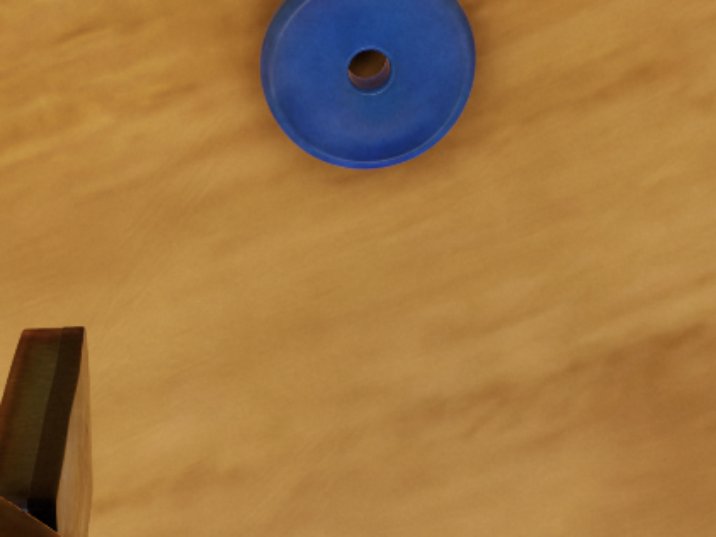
Could you check which is nearer to the camera, pixel x=585, y=527 or pixel x=53, y=214? Answer in JSON. -> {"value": "pixel x=53, y=214"}
Pixel x=585, y=527 is how far from pixel x=460, y=311? Answer in centimeters. A rough figure will do. Answer in JSON. -> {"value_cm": 6}
Judging from the image, how far is pixel x=502, y=155 from pixel x=609, y=373? Answer in centimeters. A rough figure will do. Answer in JSON. -> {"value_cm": 5}
Need depth of pixel x=143, y=259 from the camera. Answer in centimeters. A rough figure will do. Answer in JSON. -> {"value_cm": 27}
What's the camera's distance to pixel x=460, y=311? Answer in centimeters. A rough figure will do. Answer in JSON. -> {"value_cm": 28}
